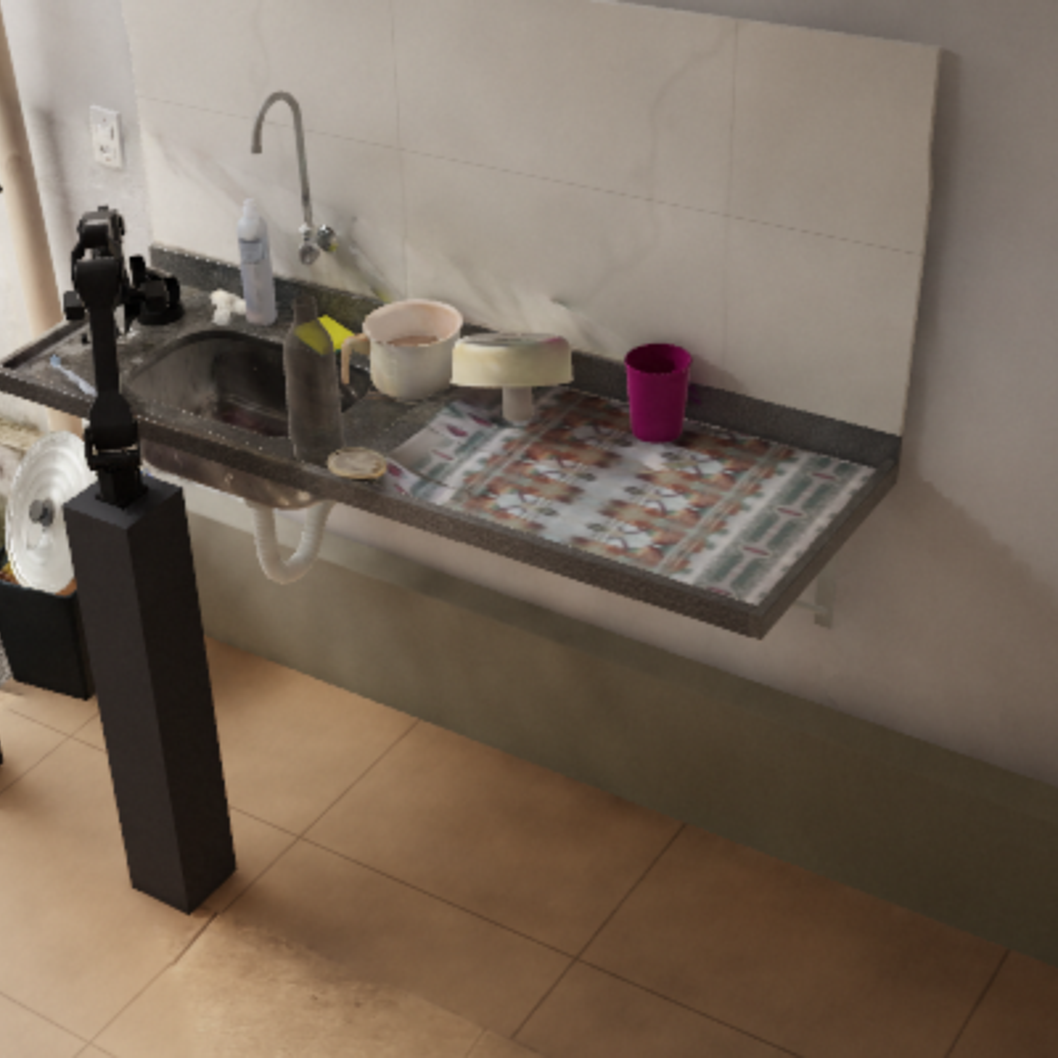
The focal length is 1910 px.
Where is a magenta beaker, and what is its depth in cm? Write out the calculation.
Pixel: (649, 371)
Opposite edges: (658, 343), (658, 443)
Apparent size = 443 - 343 = 100 px
Actual size ≈ 16.0 cm
Distance = focal length * actual size / apparent size = 1910 * 16.0 / 100 = 305.6 cm
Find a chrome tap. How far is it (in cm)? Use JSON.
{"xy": [310, 234], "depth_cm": 336.8}
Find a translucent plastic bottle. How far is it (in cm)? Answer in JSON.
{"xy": [249, 252], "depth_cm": 344.3}
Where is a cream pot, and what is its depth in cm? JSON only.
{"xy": [390, 337], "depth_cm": 332.9}
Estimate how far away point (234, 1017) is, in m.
3.247
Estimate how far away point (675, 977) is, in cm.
321.0
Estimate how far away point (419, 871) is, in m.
3.493
